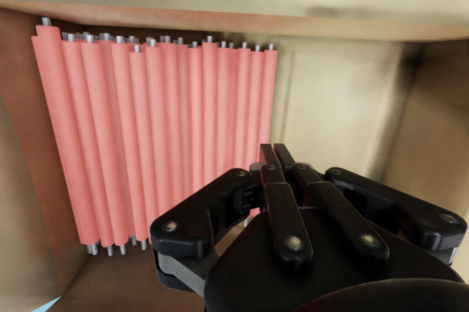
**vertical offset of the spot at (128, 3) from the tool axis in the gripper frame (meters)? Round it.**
Up: 0.11 m

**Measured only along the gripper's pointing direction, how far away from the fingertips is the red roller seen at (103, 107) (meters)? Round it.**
About 0.05 m

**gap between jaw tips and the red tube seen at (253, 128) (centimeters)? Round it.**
About 9 cm

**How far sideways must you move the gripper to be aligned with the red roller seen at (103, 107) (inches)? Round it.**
Left: 6 in

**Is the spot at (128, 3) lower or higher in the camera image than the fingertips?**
Higher

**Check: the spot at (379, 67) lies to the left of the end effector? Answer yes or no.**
No

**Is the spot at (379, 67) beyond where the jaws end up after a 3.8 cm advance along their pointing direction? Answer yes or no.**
Yes

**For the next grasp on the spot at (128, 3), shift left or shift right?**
Left

